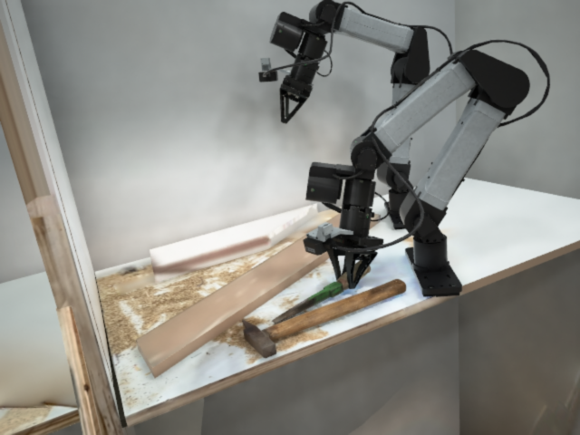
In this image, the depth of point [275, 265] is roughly 99.7 cm.
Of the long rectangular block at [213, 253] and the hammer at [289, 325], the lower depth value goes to the hammer.
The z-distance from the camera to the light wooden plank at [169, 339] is 75.7 cm.
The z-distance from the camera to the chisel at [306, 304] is 82.5 cm.
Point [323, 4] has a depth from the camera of 103.1 cm.
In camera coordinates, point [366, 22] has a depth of 107.0 cm.
